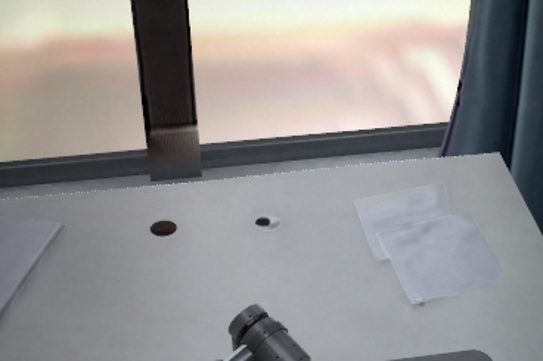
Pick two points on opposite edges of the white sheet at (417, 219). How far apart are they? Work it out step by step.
Physical size ≈ 17.7 cm
Edges: (364, 230), (451, 213)
Size in pixels = √((451 − 364)² + (230 − 213)²) = 89 px
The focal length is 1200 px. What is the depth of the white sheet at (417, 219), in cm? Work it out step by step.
Depth = focal length × physical size / size in pixels = 1200 × 17.7 / 89 = 238.7 cm
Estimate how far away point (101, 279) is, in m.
2.131
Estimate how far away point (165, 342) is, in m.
2.008
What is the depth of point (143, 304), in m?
2.082
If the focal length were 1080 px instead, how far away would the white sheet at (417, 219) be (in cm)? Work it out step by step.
Depth = focal length × physical size / size in pixels = 1080 × 17.7 / 89 = 214.8 cm
